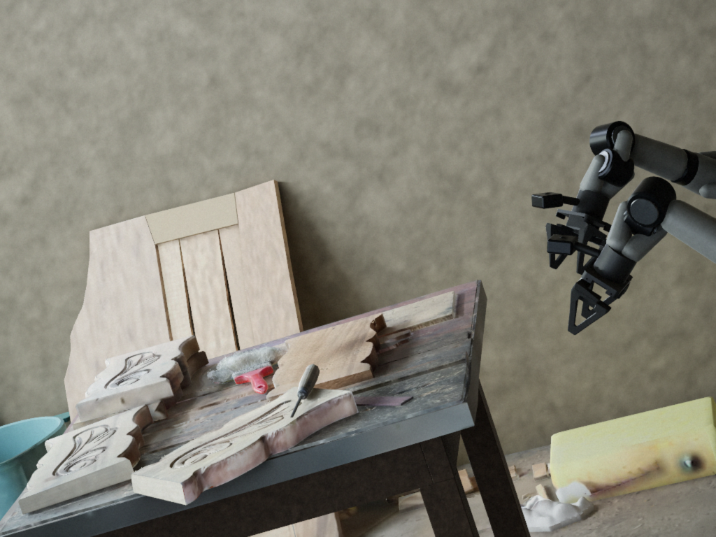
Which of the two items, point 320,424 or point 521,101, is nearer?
point 320,424

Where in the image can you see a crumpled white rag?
(543, 510)

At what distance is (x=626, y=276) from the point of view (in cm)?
348.1

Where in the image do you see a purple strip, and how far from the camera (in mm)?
(362,402), 3588 mm

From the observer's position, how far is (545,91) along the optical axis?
5485mm

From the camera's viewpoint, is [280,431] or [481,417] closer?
[280,431]

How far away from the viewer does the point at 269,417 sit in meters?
3.564

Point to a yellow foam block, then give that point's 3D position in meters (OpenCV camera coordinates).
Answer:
[679,454], at (0.750, 0.434, 5.146)

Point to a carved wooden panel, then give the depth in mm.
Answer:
(93, 466), 3621 mm

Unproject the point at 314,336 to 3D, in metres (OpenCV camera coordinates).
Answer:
(-0.079, 0.124, 4.015)

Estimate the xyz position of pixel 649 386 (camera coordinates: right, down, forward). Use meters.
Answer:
(0.743, 0.301, 5.636)

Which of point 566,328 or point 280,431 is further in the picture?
point 566,328

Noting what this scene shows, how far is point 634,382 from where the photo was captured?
5.642 m

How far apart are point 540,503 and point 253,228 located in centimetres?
107.9

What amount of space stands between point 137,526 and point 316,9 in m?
2.279

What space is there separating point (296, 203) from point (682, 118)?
1.021 m

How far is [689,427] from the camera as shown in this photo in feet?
17.107

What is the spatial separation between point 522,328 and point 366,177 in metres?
0.559

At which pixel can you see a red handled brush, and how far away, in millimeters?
(235,370), 4019 millimeters

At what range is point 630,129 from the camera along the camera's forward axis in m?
3.913

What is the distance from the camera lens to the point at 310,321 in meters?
5.803

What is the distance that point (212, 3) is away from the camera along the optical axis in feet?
18.445
